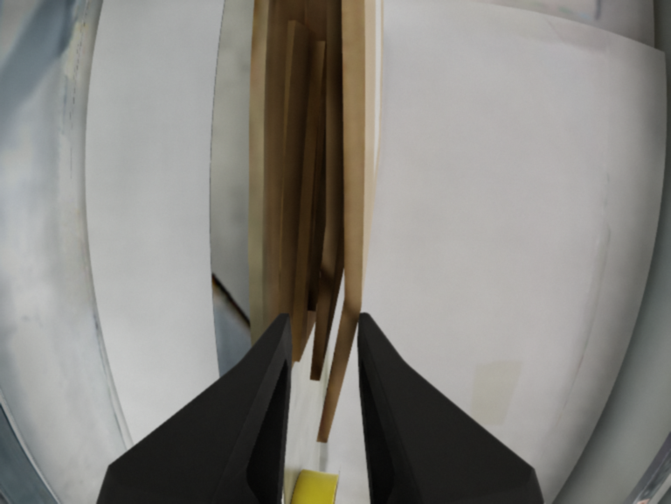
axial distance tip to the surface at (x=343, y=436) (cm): 14
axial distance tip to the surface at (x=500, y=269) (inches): 8
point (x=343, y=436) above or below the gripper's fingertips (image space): below
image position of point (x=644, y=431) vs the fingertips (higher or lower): lower
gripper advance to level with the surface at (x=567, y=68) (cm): 25
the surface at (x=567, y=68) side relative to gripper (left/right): right
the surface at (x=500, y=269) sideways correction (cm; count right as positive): +18
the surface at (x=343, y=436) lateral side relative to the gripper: right
